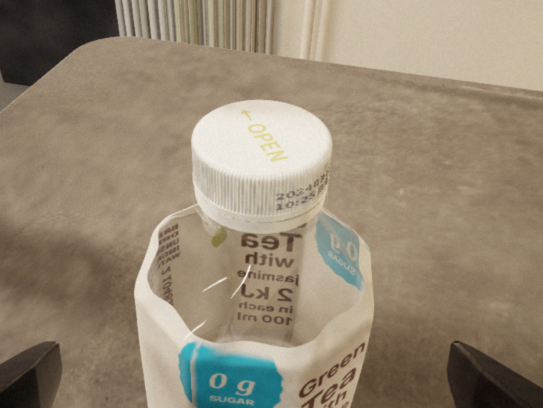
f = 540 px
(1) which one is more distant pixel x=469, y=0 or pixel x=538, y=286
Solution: pixel x=469, y=0
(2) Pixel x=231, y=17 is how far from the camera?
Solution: approx. 53.1 inches
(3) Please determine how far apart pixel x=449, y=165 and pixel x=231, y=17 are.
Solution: approx. 39.7 inches
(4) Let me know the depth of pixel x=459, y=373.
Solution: approx. 4.6 inches
